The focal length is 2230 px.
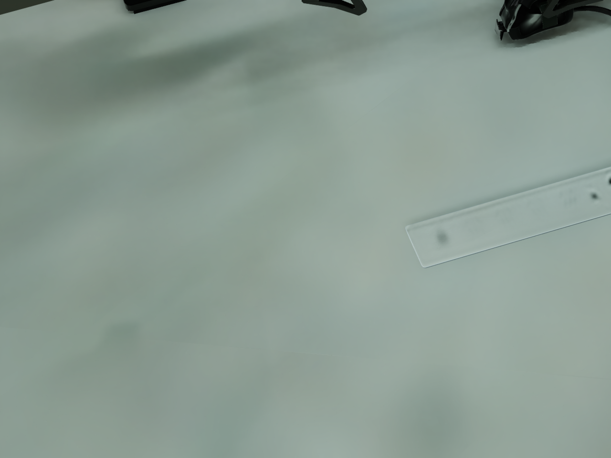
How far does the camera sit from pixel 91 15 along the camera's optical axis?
3.094 m

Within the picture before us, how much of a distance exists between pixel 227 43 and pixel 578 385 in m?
0.740

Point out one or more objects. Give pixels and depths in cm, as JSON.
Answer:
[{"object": "long flat strip", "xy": [477, 222], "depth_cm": 278.7}]

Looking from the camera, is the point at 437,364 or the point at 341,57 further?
the point at 341,57

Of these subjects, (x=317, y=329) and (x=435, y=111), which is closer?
(x=317, y=329)

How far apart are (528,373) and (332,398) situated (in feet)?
0.765

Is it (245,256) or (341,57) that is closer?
(245,256)

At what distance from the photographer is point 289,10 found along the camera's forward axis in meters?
3.064

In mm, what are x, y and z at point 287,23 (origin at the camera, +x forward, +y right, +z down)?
(3049, -24, -281)

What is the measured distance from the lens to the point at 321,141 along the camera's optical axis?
2902 mm

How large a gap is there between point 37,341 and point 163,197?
0.266 meters

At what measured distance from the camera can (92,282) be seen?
278.2 cm

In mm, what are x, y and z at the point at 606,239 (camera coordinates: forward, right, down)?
(2753, 372, 13)

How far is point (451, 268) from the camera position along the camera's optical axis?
274.5 cm

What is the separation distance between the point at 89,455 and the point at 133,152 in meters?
0.478

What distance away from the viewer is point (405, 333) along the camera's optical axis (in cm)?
268.6

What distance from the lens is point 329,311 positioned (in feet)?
8.919

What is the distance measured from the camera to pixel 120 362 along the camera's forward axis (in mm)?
2696
